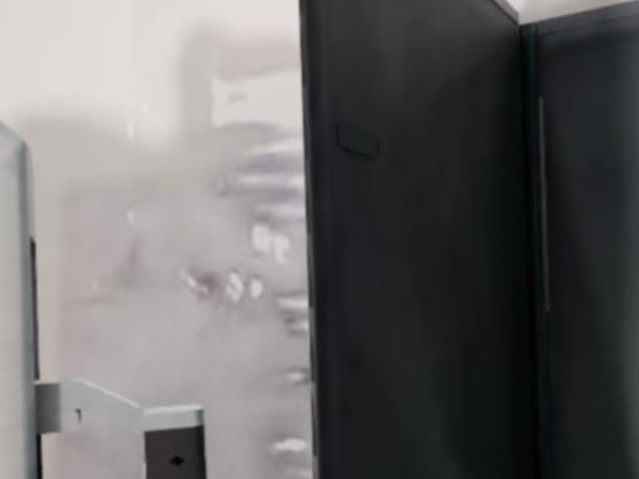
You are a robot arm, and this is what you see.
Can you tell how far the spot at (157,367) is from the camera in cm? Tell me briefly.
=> Close to 38.2 centimetres.
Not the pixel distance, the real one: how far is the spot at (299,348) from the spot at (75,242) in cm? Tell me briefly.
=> About 13.1 centimetres, straight-line.
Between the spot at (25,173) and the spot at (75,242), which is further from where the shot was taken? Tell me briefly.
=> Looks like the spot at (75,242).
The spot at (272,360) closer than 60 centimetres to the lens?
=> Yes.
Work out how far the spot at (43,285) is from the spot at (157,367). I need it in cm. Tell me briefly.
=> Estimated: 7.9 centimetres.
